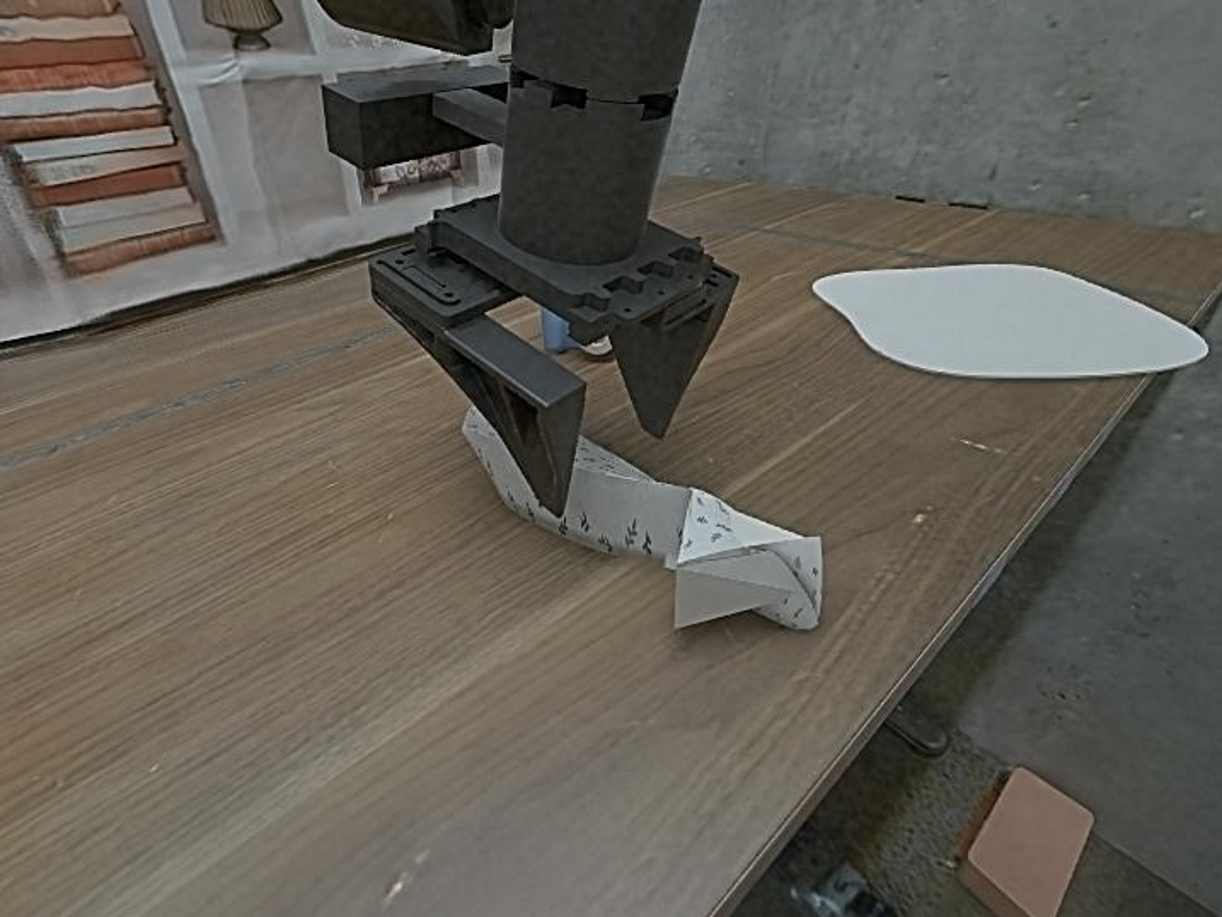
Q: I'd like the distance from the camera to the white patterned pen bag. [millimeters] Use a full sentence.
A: In camera coordinates, the white patterned pen bag has a depth of 269 millimetres.
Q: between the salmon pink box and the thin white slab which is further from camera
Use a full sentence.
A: For the salmon pink box versus the thin white slab, the deeper object is the salmon pink box.
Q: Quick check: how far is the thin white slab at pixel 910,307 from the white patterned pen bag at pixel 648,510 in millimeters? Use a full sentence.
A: The real-world distance between the thin white slab at pixel 910,307 and the white patterned pen bag at pixel 648,510 is approximately 378 millimetres.
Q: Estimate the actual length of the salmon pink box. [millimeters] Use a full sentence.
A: The longest visible dimension of the salmon pink box is 213 millimetres.
